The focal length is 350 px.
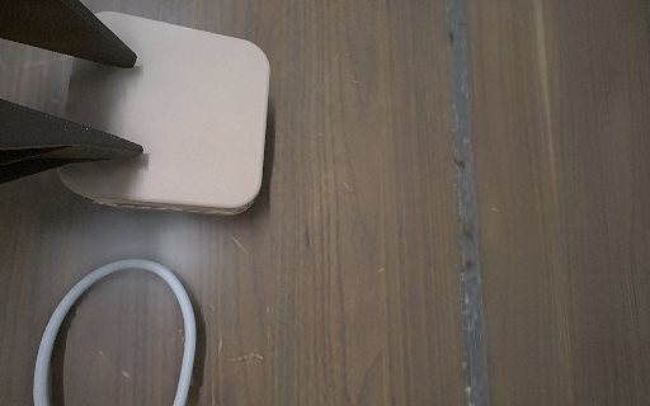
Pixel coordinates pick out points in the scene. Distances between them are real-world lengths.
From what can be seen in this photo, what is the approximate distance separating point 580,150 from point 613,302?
14.5cm

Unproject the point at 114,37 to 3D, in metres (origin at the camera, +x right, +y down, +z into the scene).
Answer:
(-0.094, -0.074, 0.155)

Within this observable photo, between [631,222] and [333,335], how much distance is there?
1.052ft

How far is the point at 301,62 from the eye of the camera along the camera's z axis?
25.9cm

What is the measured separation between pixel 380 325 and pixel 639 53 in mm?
411

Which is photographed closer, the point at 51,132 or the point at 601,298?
the point at 51,132

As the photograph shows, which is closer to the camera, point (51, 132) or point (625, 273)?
point (51, 132)

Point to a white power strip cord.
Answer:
(111, 268)

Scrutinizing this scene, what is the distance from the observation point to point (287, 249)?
0.782 feet

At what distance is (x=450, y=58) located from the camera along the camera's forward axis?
0.300m

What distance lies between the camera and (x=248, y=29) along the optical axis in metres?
0.249

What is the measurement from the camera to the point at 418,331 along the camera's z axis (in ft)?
0.852

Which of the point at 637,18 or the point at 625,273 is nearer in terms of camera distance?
the point at 625,273

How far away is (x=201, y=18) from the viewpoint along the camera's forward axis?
24.0 centimetres

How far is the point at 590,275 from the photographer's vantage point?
0.317m

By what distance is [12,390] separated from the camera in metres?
0.186

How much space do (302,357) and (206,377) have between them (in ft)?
0.201

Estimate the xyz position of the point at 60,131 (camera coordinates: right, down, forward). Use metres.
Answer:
(-0.091, -0.025, 0.120)
